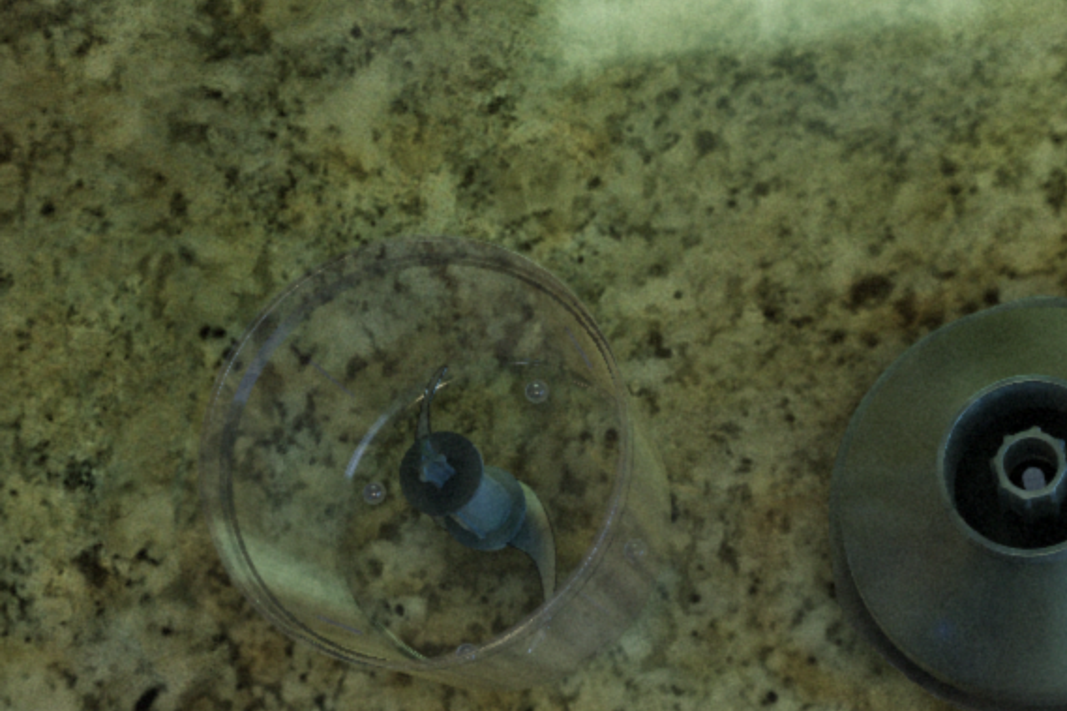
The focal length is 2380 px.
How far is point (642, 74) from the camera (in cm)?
84.0
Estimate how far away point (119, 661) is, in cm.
83.6
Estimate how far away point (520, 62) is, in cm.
85.0
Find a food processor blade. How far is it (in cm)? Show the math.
Pixel: (522, 520)
Opposite edges: (437, 523), (508, 472)
Span in the image = √((508 - 437)² + (523 - 472)²) = 87 px
Real span ≈ 3.1 cm
Distance from the camera = focal length · real span / span in the image = 2380 · 3.1 / 87 = 84.8 cm
